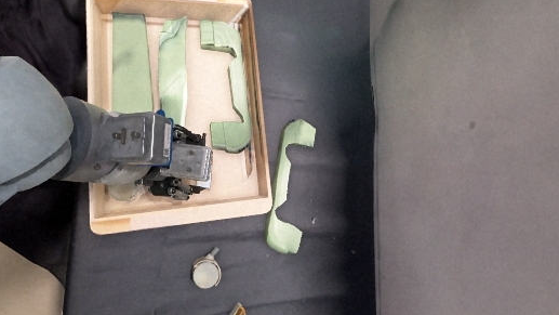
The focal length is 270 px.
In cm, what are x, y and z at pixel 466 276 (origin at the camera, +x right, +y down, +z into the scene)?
(26.4, 17.5, 41.0)

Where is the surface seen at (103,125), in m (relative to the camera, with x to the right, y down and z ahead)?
(-0.154, -0.028, 0.214)

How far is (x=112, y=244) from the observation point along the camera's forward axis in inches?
16.22

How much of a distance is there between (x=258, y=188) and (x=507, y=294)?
36.7cm

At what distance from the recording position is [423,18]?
0.530 meters

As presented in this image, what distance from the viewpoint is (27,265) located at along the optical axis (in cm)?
65.5

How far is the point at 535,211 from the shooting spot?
1.132 feet

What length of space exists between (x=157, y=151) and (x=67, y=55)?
606 millimetres

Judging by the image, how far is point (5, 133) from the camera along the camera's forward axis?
0.468 feet

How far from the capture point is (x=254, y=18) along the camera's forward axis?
0.562 meters

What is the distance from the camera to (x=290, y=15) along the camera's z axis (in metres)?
0.589

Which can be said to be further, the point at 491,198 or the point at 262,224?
the point at 262,224

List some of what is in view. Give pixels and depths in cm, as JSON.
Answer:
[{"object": "long green strip", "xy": [172, 29], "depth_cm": 48.4}, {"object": "green handle", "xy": [287, 234], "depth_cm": 49.4}, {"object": "long green bar", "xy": [140, 86], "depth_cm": 44.7}]

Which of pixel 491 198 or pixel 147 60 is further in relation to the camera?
pixel 147 60

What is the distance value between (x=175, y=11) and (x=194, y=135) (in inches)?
12.70

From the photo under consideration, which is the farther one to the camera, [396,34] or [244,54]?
[396,34]

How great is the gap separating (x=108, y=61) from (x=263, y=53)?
0.952 feet

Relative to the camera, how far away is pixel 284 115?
549 mm
